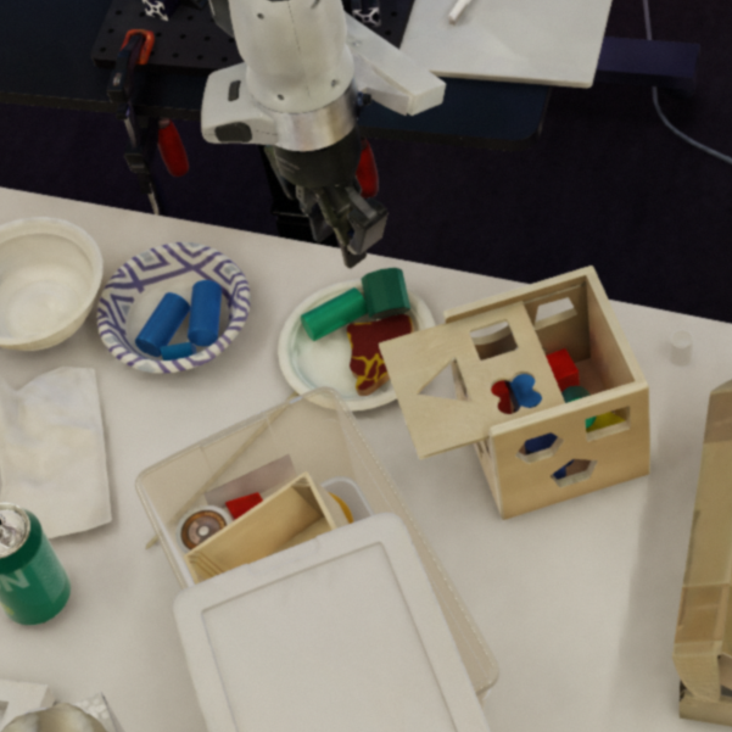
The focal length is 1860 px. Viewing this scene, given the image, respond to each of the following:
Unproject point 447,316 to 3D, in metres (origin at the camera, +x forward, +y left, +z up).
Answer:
(1.610, -0.071, 0.043)

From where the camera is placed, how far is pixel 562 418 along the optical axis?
1.543m

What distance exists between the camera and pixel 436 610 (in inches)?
57.50

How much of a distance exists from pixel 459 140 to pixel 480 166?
1.158m

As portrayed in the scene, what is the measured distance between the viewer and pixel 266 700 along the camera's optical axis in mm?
1449

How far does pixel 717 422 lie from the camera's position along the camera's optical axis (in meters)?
1.554

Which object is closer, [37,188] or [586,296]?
[586,296]

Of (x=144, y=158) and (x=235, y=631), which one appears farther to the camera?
(x=144, y=158)

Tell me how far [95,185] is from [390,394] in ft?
4.432

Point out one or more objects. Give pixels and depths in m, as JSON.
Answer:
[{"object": "wooden shape sorter cube", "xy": [525, 490], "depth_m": 1.619}, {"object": "white crumpled sheet", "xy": [61, 462], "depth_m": 1.730}, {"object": "green eight sided block", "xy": [395, 295], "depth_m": 1.755}, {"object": "green soda can", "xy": [5, 548], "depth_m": 1.562}, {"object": "white bowl", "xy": [20, 291], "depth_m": 1.866}, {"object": "green cylinder", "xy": [322, 327], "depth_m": 1.765}]

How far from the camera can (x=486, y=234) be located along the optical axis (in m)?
2.795

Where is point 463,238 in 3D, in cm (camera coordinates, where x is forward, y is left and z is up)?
(279.7, -14.7, 19.3)

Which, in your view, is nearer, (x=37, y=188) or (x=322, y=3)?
(x=322, y=3)

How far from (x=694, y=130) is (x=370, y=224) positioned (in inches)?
55.37

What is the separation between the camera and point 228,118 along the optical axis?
150.2cm

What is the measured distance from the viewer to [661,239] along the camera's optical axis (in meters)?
2.747

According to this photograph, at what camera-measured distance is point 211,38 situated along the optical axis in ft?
5.961

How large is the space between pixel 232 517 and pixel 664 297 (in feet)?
3.915
